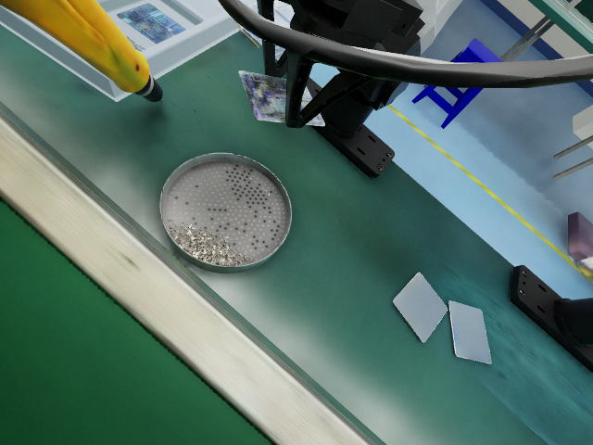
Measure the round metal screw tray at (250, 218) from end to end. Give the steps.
Actual size ≈ 13.2 cm
Edge pixels: (160, 213), (291, 213)
Size in pixels = 291 − 160 = 131 px
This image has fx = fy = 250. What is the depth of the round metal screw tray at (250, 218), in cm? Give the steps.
Distance = focal length × actual size / size in pixels = 250 × 13.2 / 131 = 25.2 cm
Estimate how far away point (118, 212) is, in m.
0.240
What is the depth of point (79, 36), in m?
0.150
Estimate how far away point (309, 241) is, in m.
0.300
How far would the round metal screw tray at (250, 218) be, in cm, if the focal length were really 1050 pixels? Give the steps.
Distance = focal length × actual size / size in pixels = 1050 × 13.2 / 131 = 105.8 cm
